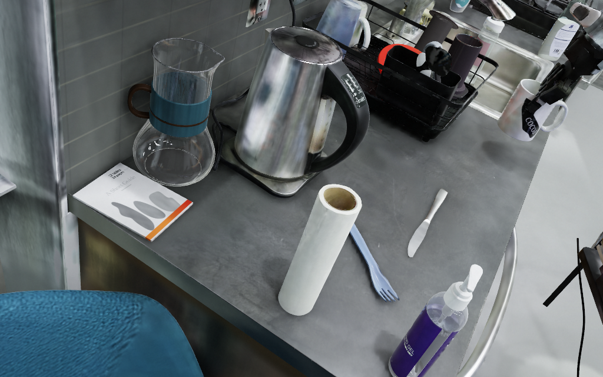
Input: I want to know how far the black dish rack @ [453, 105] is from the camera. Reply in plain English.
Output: I'd estimate 1033 mm.
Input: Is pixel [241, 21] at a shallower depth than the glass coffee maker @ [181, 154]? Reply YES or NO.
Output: NO
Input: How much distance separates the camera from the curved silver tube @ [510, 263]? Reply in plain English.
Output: Looks like 1043 mm.
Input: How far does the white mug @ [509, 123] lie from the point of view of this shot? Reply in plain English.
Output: Estimated at 1126 mm.
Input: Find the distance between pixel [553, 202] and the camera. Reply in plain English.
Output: Around 2681 mm.
